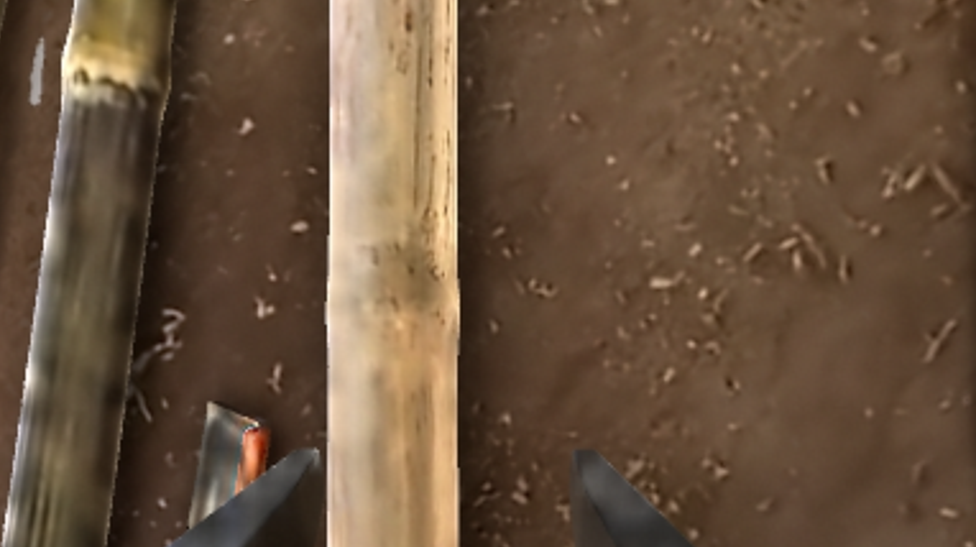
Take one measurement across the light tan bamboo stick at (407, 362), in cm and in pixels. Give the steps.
True size ≈ 3.2 cm
Edges: (329, 362), (456, 362)
Apparent size = 456 − 329 = 127 px
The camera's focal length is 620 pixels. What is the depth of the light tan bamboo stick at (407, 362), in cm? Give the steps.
Distance from the camera = focal length × true size ÷ apparent size = 620 × 3.2 ÷ 127 = 15.6 cm
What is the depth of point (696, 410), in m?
0.168
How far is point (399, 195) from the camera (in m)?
0.149
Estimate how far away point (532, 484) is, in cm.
17.5
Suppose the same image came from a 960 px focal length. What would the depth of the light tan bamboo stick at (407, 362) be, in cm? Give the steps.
Distance from the camera = focal length × true size ÷ apparent size = 960 × 3.2 ÷ 127 = 24.2 cm
